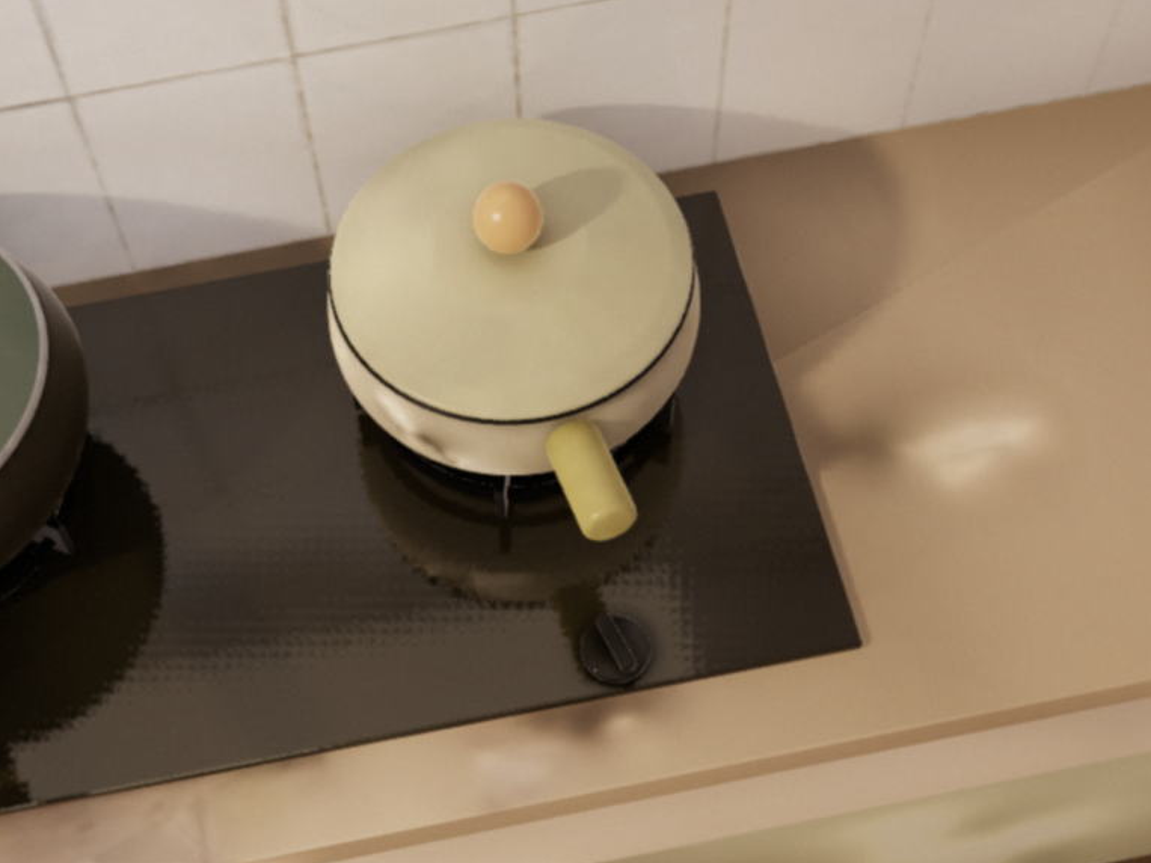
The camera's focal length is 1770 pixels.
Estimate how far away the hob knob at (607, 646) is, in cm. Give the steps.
Actual span ≈ 4.5 cm
Edge pixels: (582, 638), (648, 660)
Apparent span = √((648 - 582)² + (660 - 638)²) = 70 px
Depth = focal length · actual span / apparent span = 1770 · 4.5 / 70 = 113.8 cm
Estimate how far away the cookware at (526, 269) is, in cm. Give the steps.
Actual span ≈ 23.4 cm
Edge pixels: (330, 269), (692, 269)
Apparent span = 692 - 330 = 362 px
Depth = focal length · actual span / apparent span = 1770 · 23.4 / 362 = 114.4 cm
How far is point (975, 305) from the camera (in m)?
1.30
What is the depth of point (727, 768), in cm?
113.4
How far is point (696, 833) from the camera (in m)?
1.26
